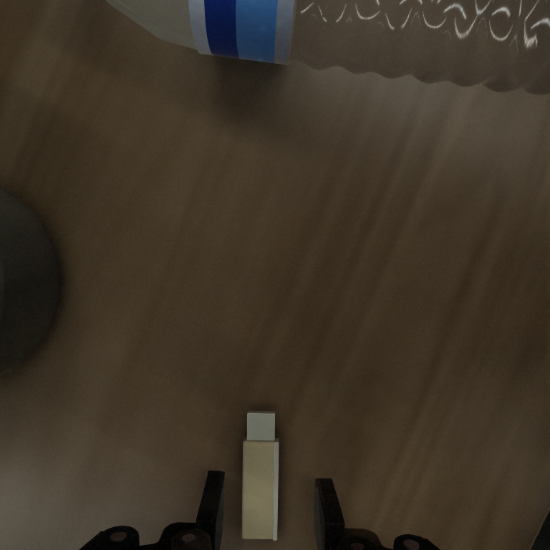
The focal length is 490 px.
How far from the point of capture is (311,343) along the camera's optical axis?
0.212 m

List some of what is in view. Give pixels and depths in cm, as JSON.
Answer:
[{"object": "memory stick", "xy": [253, 474], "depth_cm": 21.0}]

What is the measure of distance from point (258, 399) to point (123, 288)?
0.248ft

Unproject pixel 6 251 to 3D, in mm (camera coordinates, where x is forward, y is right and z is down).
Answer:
(169, -93, -8)

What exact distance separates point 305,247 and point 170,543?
4.74 inches

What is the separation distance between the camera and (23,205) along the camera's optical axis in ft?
0.665

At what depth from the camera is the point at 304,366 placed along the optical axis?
212mm

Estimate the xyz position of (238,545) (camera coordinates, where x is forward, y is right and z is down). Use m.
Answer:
(0.217, -0.016, 0.120)

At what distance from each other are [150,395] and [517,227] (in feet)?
0.569

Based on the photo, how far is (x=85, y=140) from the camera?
0.677 ft

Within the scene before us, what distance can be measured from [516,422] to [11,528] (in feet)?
0.745

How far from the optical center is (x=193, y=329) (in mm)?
211

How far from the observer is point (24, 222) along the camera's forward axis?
0.629 ft

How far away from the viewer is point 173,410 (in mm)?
214

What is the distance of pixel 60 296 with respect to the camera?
0.691 feet
